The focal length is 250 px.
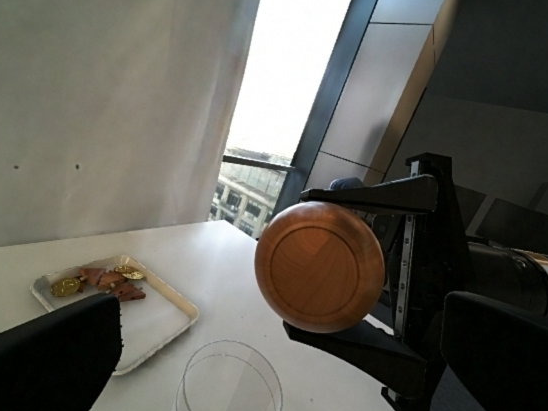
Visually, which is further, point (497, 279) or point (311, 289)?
point (497, 279)

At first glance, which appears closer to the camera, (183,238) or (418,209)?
(418,209)

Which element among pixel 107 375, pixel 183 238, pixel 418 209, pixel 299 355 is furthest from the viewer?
pixel 183 238

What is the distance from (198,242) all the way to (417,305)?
0.638m

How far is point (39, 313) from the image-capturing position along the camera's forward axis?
35.9cm

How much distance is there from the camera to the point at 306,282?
130mm

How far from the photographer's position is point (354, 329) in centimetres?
17.1

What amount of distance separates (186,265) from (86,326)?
1.903 ft

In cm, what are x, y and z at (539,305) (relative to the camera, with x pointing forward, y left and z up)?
(15.9, -15.3, -5.8)

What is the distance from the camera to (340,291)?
12.6cm

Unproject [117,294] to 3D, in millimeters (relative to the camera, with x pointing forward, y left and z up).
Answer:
(426, 273, -156)

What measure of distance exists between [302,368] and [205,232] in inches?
19.20

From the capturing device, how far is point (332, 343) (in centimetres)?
14.9

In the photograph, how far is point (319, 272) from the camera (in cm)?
12.9

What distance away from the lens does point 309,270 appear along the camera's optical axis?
13.0 centimetres

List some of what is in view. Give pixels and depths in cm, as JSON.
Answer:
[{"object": "brown wooden cup", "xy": [308, 285], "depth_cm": 12.9}, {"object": "gold coin", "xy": [65, 283], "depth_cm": 40.9}]

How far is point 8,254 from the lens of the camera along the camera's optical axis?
0.435 metres

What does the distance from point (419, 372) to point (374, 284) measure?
6.0 centimetres
